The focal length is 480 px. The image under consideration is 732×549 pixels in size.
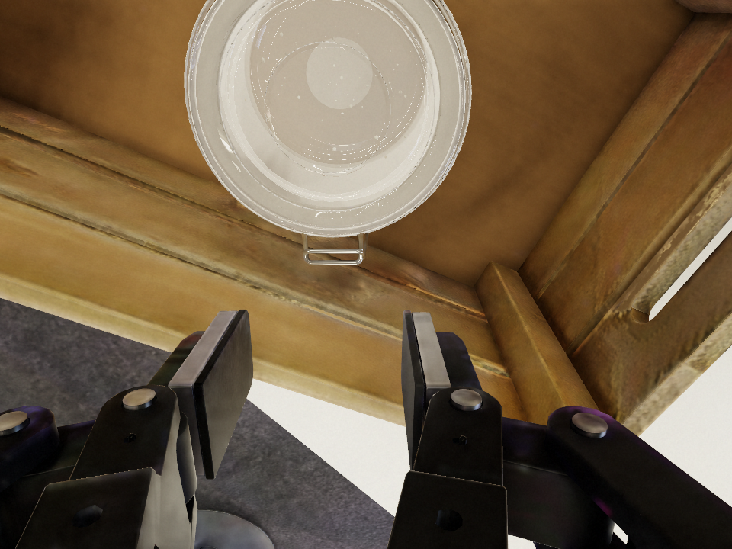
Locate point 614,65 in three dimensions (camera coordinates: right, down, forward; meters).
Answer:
(0.128, -0.107, 0.248)

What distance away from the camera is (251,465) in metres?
1.455

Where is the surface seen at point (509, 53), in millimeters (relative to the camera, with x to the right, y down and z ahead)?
(73, -112, 245)

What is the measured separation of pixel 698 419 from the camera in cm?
37.8

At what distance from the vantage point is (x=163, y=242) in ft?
0.678

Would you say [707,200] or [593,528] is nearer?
[593,528]

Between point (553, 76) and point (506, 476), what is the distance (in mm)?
232

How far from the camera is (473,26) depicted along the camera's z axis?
9.39 inches

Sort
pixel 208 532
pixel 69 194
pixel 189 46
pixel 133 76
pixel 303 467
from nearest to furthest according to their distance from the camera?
pixel 189 46
pixel 69 194
pixel 133 76
pixel 303 467
pixel 208 532

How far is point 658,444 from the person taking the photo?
0.391 metres

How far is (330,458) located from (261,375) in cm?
24.8

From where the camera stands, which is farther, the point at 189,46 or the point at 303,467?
the point at 303,467

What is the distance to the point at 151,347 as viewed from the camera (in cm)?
124.1

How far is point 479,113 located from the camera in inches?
10.18

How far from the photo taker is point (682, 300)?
18.3 cm

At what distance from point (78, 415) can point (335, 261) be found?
145.8cm

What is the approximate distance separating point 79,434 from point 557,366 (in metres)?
0.191
